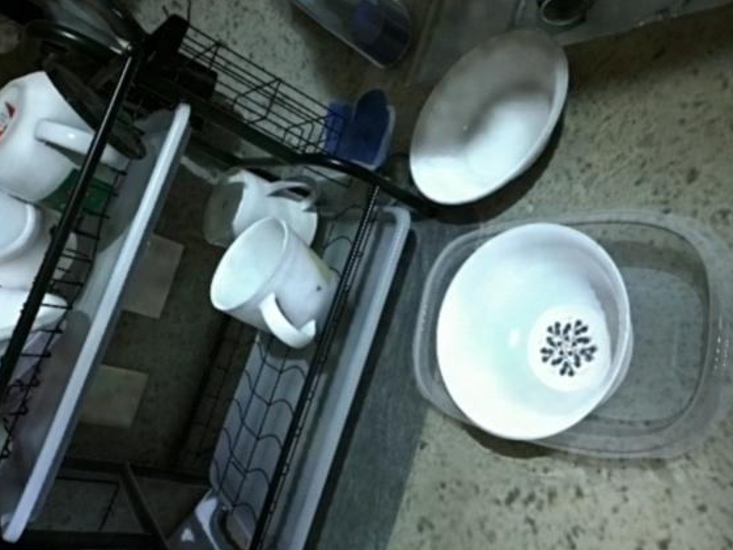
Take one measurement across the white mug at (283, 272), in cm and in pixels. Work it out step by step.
Real size ~ 9.7 cm
Edge pixels: (255, 327), (301, 238)
Size in pixels = sqrt((301 - 255)**2 + (327 - 238)**2) = 100 px
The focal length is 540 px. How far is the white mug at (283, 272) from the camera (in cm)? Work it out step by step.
Depth = focal length * real size / size in pixels = 540 * 9.7 / 100 = 52.4 cm
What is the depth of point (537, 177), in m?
0.487
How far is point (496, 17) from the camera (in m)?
0.798
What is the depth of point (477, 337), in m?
0.427
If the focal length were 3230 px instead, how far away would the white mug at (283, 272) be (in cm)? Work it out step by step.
Depth = focal length * real size / size in pixels = 3230 * 9.7 / 100 = 313.3 cm
